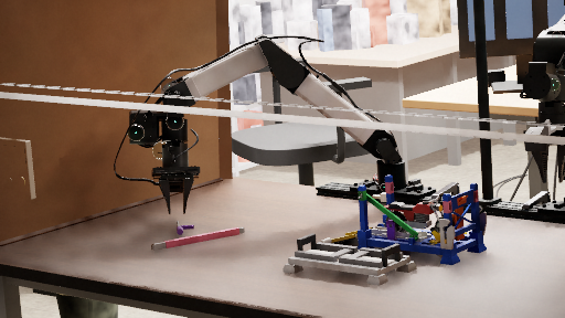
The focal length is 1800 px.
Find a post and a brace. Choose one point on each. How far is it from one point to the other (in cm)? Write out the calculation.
Post: at (362, 208), depth ≈ 356.9 cm
Brace: at (384, 211), depth ≈ 355.2 cm
Offset in the image plane ≈ 4.3 cm
Depth offset = 356.9 − 355.2 = 1.7 cm
Straight-line distance = √(offset in the image plane² + depth offset²) = √(4.3² + 1.7²) = 4.6 cm
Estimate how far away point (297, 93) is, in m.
3.92
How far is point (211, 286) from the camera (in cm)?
342.5
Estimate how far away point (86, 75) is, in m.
4.00
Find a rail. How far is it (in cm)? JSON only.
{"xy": [188, 241], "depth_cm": 375.4}
